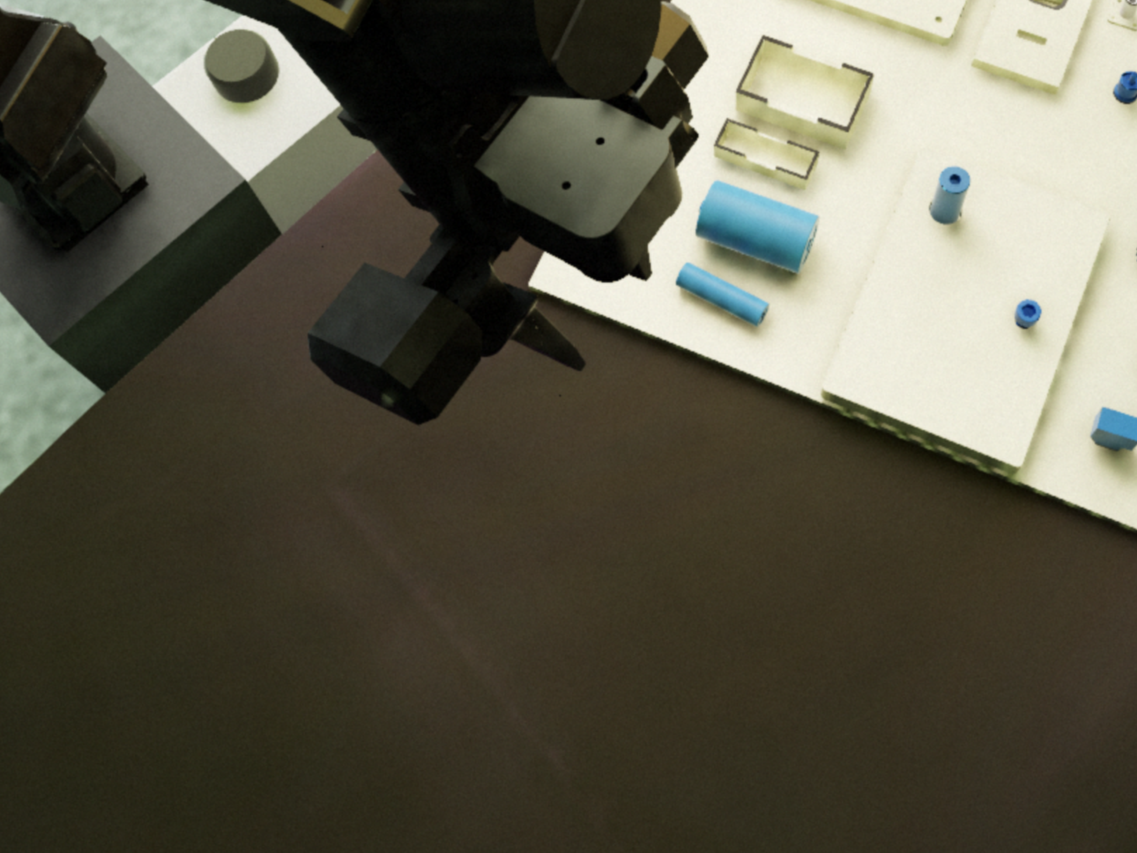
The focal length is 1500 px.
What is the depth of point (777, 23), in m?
0.866
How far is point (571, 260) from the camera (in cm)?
51.2
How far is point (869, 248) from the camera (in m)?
0.807
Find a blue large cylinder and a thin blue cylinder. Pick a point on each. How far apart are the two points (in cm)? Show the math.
Blue large cylinder: pixel (741, 212), depth ≈ 78.4 cm
Thin blue cylinder: pixel (754, 305), depth ≈ 78.2 cm
Offset in the image plane ≈ 4.9 cm
Depth offset = 78.4 - 78.2 = 0.2 cm
Straight-line distance = sqrt(offset in the image plane^2 + depth offset^2) = sqrt(4.9^2 + 0.2^2) = 4.9 cm
